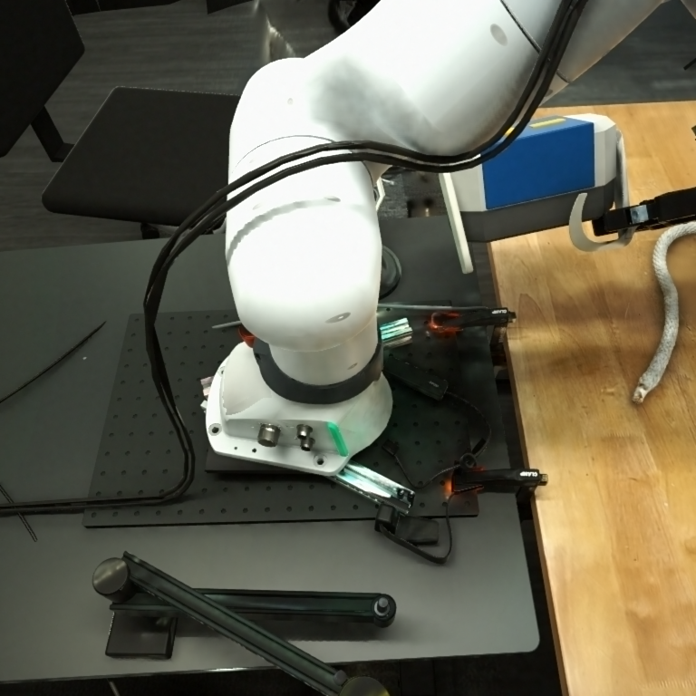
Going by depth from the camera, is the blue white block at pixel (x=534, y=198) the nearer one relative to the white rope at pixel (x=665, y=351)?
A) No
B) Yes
B) Yes
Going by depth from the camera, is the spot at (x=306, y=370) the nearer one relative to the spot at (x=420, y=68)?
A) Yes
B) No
B) No
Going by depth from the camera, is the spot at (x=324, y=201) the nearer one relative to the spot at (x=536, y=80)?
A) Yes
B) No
B) No
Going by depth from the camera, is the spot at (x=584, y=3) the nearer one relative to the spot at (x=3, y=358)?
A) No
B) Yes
B) Yes
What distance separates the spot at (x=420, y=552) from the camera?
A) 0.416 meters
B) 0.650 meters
B) 0.650 meters
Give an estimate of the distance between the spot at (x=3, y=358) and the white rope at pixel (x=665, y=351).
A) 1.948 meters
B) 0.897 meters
B) 0.897 meters
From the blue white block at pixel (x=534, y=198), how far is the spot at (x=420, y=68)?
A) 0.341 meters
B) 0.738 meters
A) 0.341 meters
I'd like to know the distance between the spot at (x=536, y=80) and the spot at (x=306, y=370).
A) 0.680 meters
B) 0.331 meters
B) 0.331 meters
